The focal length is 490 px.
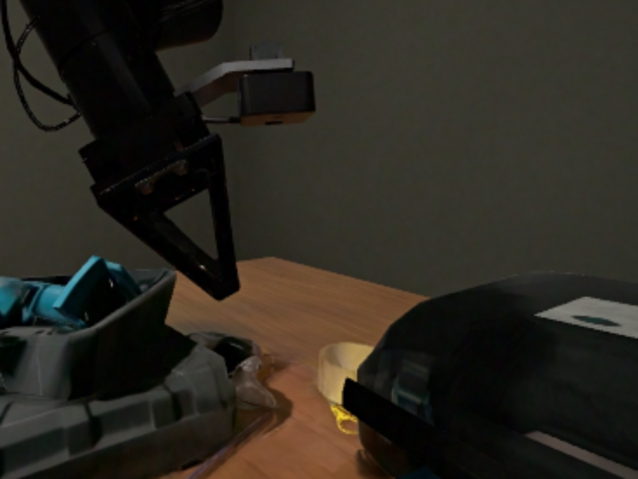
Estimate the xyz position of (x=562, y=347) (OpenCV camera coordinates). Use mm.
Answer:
(170, 75, 409)

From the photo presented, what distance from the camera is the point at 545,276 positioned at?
574 millimetres

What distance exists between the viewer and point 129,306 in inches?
17.78

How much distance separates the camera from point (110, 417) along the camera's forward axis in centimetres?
41.0

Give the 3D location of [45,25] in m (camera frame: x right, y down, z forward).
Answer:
(-0.152, -0.119, 0.237)

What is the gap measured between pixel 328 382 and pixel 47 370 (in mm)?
308

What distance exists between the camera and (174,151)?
0.724ft

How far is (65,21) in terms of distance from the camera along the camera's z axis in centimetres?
23.4

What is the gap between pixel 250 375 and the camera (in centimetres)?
60.8

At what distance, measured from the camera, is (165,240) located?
0.765 feet

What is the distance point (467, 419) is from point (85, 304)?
1.107 feet

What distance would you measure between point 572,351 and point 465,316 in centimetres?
7.2

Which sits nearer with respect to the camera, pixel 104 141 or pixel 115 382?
pixel 104 141

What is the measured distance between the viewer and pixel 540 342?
16.51 inches

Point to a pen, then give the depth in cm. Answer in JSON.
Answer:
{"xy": [217, 457], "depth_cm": 46.2}

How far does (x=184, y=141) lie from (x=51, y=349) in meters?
0.24

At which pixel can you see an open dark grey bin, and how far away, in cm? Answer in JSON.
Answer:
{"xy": [26, 351], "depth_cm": 39.7}

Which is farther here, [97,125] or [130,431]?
[130,431]

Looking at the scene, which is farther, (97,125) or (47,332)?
(47,332)
